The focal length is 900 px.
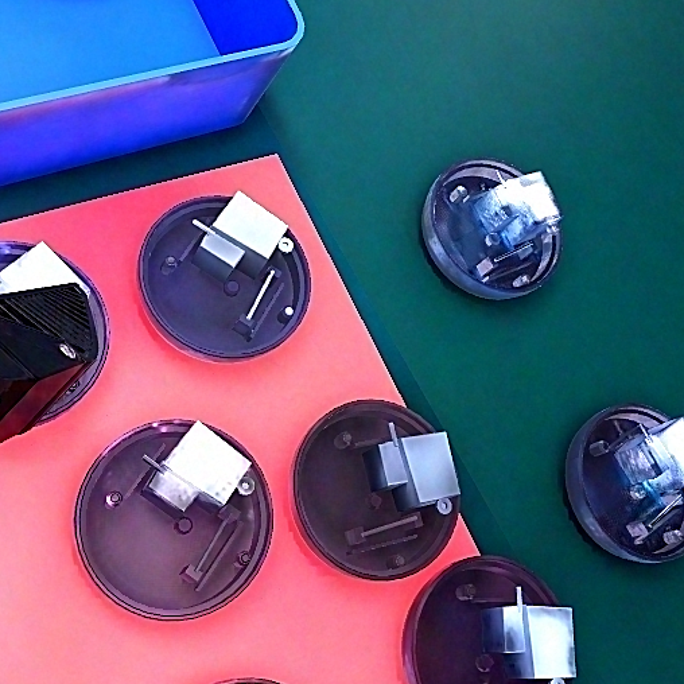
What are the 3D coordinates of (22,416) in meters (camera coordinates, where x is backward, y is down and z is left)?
(-0.208, 0.017, 0.073)

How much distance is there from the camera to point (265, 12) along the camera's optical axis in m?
0.337

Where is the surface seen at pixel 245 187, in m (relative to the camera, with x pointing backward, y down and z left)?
(-0.363, -0.062, 0.039)

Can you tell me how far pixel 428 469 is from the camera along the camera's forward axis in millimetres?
322

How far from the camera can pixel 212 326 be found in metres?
0.332

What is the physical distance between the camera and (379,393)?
1.163 ft

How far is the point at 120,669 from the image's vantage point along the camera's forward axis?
0.292m

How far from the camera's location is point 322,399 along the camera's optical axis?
345 millimetres

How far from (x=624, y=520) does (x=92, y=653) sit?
21.1cm

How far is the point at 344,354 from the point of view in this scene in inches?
13.95

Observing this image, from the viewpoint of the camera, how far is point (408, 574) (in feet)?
1.041

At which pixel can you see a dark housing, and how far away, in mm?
(197, 278), 336 mm
